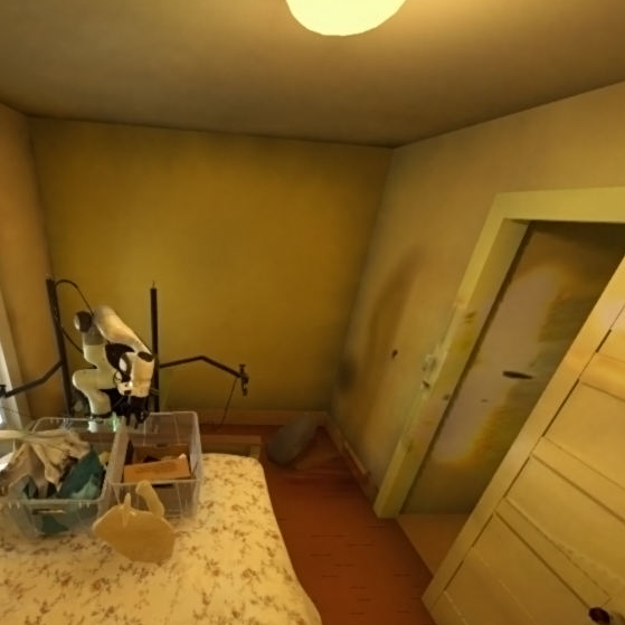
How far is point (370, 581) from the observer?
78.80 inches

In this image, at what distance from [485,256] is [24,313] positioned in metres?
2.843

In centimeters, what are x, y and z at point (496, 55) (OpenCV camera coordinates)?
(49.2, -72.3, 160.9)

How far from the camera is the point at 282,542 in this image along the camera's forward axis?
130.3cm

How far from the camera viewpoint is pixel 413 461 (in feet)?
8.260

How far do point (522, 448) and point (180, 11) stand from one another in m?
1.989

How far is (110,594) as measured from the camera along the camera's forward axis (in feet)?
2.815

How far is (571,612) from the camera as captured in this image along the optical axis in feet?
4.488

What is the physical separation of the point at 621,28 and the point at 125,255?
269.1cm

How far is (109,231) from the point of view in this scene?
2.754 meters

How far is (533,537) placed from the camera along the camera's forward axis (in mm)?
1558

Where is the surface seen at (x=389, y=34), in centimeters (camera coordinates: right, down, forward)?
(15.1, -74.3, 142.0)

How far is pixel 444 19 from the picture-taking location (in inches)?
53.02

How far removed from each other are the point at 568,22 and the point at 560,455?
132.9 centimetres
